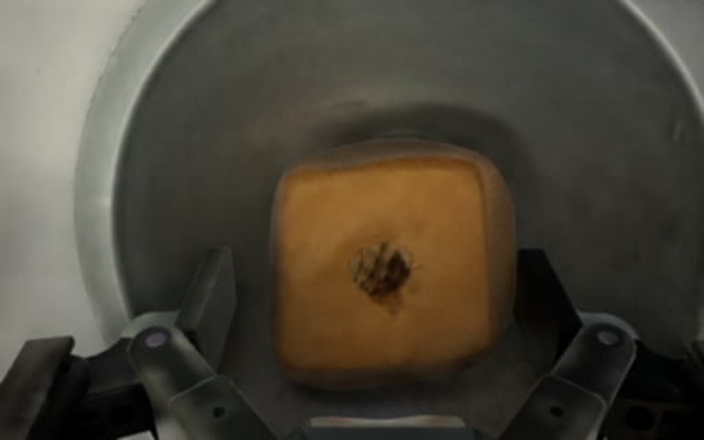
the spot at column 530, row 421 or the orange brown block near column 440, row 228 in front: The spot at column 530, row 421.
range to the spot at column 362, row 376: 147 millimetres.
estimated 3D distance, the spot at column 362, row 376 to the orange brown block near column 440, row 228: 44 millimetres.
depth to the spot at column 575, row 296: 169 millimetres.
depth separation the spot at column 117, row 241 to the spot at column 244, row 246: 42 millimetres.
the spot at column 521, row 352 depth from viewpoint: 176 millimetres.
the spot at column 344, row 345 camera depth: 144 millimetres.
